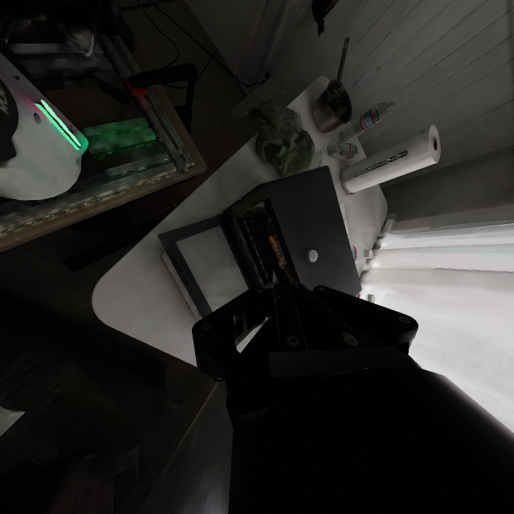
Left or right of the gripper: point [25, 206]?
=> left
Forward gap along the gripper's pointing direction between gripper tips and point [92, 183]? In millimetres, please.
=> 194 millimetres
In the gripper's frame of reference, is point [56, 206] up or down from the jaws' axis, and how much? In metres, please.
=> up 0.073 metres
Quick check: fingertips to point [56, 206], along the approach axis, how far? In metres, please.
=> 0.151 metres
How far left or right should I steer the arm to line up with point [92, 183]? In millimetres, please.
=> left 331 millimetres
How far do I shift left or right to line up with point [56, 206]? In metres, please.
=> left 0.365 metres
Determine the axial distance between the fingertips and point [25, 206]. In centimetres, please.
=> 14.4 centimetres
